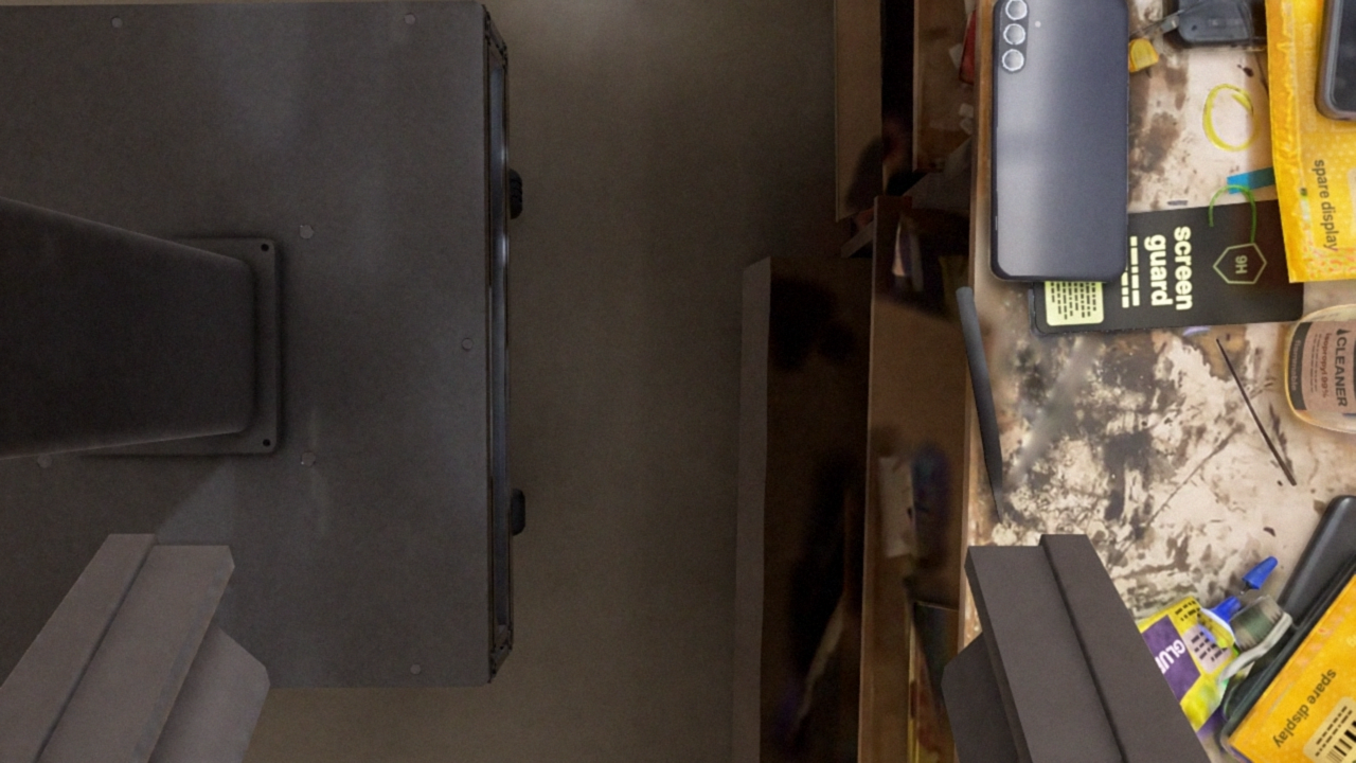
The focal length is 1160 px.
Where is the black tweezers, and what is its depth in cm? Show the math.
Pixel: (986, 407)
Opposite edges: (964, 287), (1002, 507)
Apparent size = sqrt((1002 - 964)**2 + (507 - 287)**2) = 223 px
Physical size ~ 12.3 cm
Depth = focal length * physical size / apparent size = 1160 * 12.3 / 223 = 64.0 cm
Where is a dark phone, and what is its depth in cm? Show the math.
Pixel: (1077, 75)
Opposite edges: (992, 139), (1128, 141)
Apparent size = sqrt((1128 - 992)**2 + (141 - 139)**2) = 136 px
Physical size ~ 7.4 cm
Depth = focal length * physical size / apparent size = 1160 * 7.4 / 136 = 63.1 cm
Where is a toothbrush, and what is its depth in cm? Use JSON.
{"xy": [1261, 628], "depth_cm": 62.2}
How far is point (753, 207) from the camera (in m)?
1.362
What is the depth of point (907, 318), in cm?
93.2
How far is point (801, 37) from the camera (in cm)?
136.1
